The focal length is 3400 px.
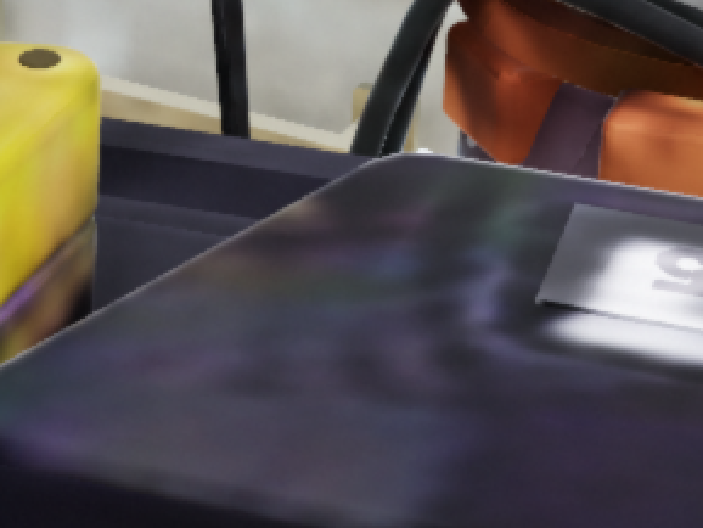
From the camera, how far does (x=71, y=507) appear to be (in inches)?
15.25

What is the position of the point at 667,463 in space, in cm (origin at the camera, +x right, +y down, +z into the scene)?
(3.6, 2.3, 39.3)

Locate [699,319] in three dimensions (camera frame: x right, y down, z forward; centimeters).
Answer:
(4.3, 0.7, 42.2)

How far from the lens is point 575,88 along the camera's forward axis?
65.8 cm

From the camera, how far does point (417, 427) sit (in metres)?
0.397

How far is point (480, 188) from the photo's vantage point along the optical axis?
0.452 meters

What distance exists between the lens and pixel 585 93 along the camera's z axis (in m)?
0.656

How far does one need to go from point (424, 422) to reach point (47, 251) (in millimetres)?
102

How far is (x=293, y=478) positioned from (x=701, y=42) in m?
0.261

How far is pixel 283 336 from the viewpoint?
0.414 m

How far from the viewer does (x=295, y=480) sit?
0.385 meters

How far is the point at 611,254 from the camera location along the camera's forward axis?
0.436 metres

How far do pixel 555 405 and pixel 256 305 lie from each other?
0.136ft

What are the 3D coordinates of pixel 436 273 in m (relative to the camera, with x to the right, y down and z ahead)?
(0.011, 0.001, 0.430)

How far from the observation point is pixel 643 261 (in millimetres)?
435
